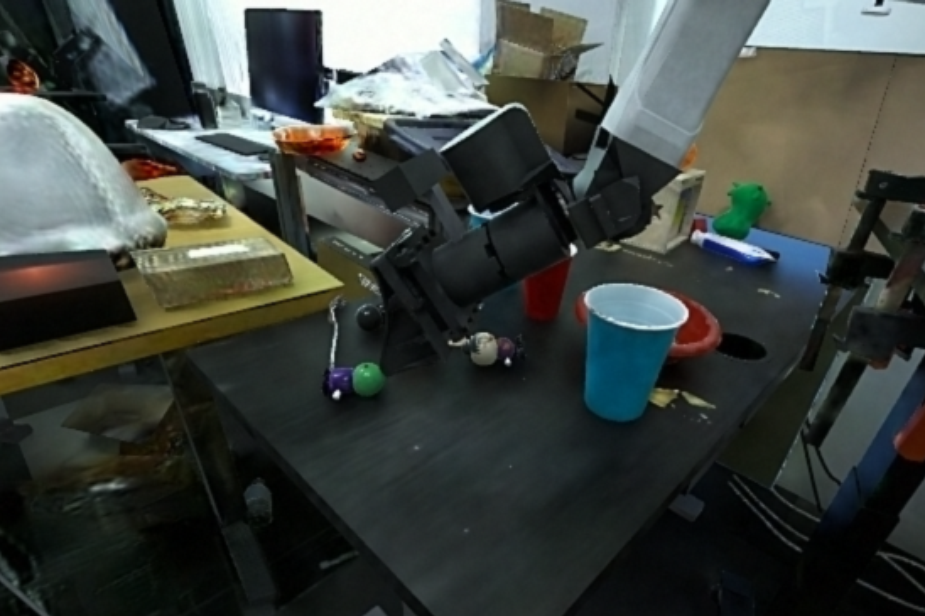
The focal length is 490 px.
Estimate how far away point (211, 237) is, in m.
0.789
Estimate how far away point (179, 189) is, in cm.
100.9
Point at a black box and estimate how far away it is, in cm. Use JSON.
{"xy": [19, 302], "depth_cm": 46.7}
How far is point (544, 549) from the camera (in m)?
0.359
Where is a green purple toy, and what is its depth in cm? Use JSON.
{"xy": [345, 383], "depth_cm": 48.5}
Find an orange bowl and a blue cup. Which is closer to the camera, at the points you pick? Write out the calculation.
Orange bowl: pixel (291, 137), depth ≈ 115.2 cm
Blue cup: pixel (628, 321), depth ≈ 50.9 cm
Depths: 50.9 < 115.2
Closer to the camera: blue cup
